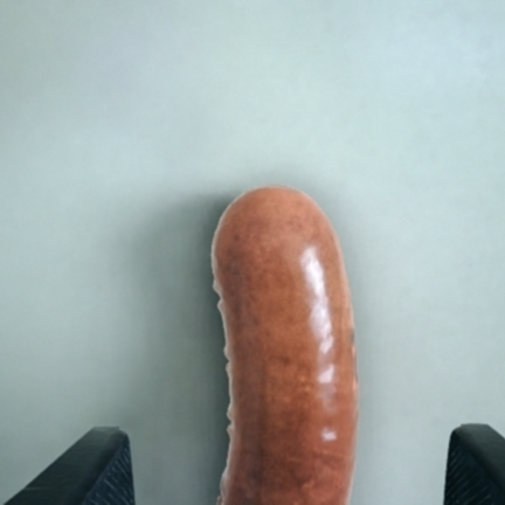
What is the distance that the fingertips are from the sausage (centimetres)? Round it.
3
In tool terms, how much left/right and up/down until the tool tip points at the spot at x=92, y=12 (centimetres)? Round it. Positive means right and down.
(-4, -7)
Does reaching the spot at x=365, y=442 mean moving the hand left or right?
right
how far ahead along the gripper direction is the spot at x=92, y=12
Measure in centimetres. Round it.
7
